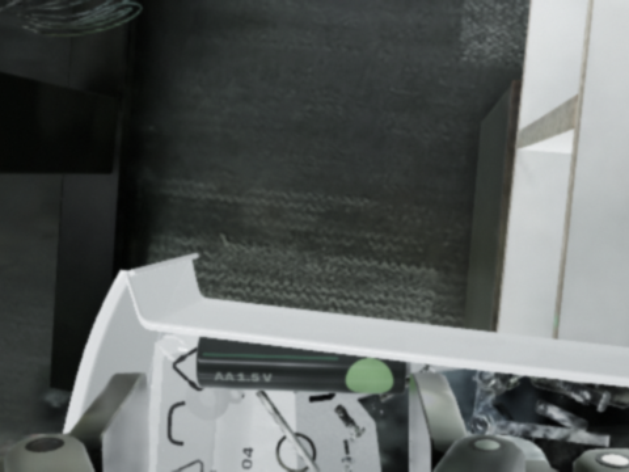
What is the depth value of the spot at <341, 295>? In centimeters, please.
It's roughly 114.4 cm from the lens.
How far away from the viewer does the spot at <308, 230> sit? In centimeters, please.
Approximately 114.5 cm.
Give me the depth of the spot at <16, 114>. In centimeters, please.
Roughly 85.4 cm from the viewpoint.
